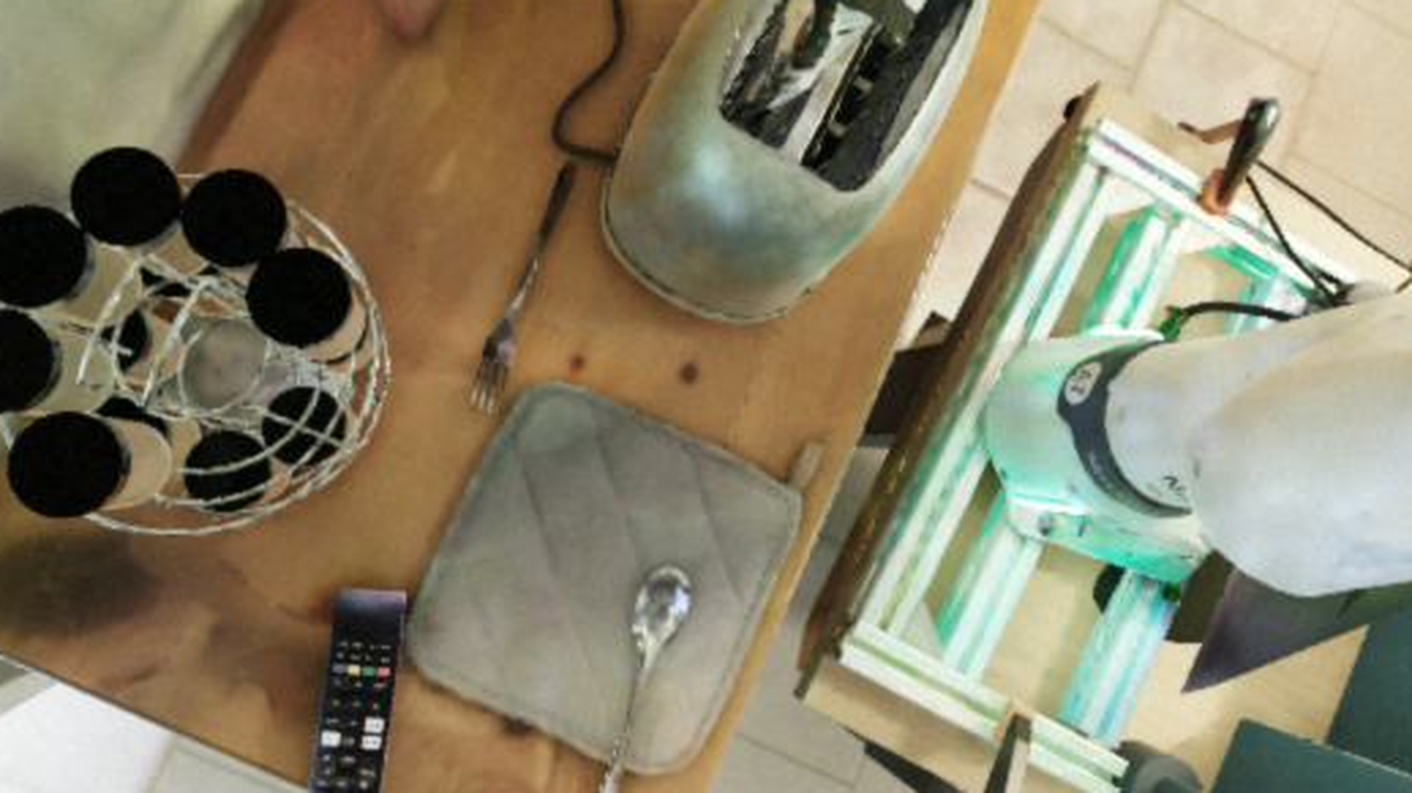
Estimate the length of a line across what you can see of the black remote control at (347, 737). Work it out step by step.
Real size ~ 4.2 cm
Opposite edges: (316, 733), (386, 743)
Size in pixels = sqrt((386 - 316)**2 + (743 - 733)**2) = 71 px
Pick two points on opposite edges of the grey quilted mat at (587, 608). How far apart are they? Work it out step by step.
Real size ~ 21.1 cm
Opposite edges: (537, 727), (667, 425)
Size in pixels = sqrt((667 - 537)**2 + (727 - 425)**2) = 329 px
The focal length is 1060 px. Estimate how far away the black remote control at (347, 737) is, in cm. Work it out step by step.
Distance from the camera = focal length * real size / size in pixels = 1060 * 4.2 / 71 = 62.7 cm
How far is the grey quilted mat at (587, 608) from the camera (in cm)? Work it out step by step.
Distance from the camera = focal length * real size / size in pixels = 1060 * 21.1 / 329 = 68.0 cm
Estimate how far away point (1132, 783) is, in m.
0.832
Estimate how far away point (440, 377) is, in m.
0.706
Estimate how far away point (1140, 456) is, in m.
0.682
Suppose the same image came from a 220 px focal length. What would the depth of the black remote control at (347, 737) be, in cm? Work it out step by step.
Distance from the camera = focal length * real size / size in pixels = 220 * 4.2 / 71 = 13.0 cm
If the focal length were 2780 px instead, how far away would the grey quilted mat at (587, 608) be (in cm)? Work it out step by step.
Distance from the camera = focal length * real size / size in pixels = 2780 * 21.1 / 329 = 178.3 cm
